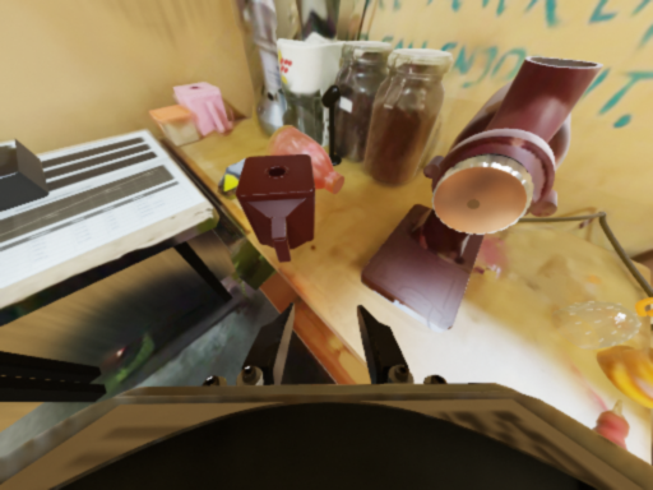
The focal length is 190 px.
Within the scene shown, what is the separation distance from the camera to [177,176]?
394mm

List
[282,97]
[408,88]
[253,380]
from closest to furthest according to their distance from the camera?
1. [253,380]
2. [408,88]
3. [282,97]

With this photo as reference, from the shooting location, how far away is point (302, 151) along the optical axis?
13.78 inches

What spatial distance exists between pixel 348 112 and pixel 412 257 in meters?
0.345

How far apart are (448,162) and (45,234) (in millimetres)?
541

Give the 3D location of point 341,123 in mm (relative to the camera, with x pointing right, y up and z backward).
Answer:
(34, 282, -448)

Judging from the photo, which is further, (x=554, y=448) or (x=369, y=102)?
(x=369, y=102)

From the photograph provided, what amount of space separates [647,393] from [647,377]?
0.016m

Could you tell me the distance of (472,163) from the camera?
0.130 metres

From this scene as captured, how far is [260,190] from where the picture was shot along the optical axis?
0.796 feet

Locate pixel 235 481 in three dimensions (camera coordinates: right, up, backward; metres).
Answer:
(-0.007, -0.018, -0.015)

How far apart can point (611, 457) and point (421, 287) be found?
0.271 meters

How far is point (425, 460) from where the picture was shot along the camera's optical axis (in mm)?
15

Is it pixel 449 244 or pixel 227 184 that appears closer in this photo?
pixel 449 244

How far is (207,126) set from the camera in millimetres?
560

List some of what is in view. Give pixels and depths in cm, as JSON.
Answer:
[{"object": "printed chart sheet", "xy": [77, 215], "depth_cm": 31.9}]

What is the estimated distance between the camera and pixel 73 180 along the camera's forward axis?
1.246ft

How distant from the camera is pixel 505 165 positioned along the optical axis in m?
0.120
